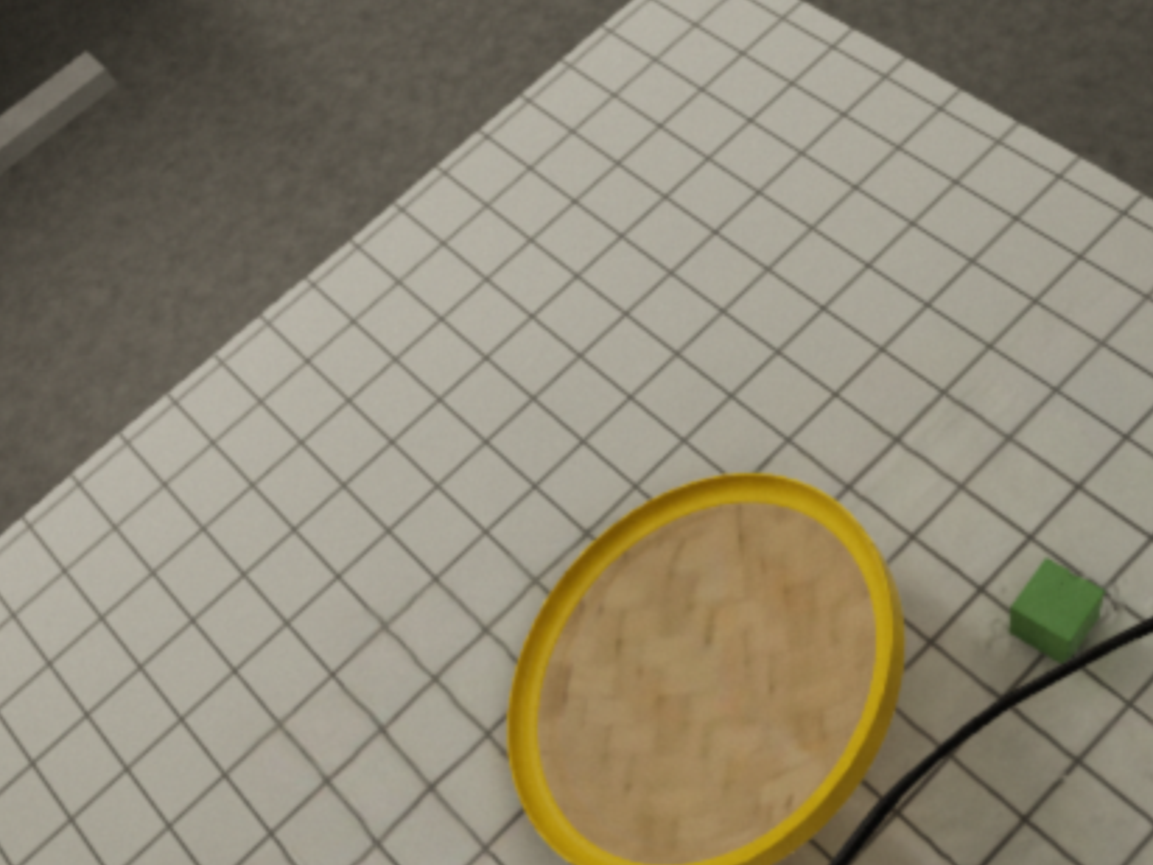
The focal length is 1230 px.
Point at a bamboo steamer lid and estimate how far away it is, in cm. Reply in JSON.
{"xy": [745, 597], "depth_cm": 64.3}
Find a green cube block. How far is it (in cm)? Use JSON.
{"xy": [1039, 617], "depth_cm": 59.9}
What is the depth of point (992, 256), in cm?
73.3
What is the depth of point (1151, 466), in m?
0.658
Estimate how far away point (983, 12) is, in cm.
182.8
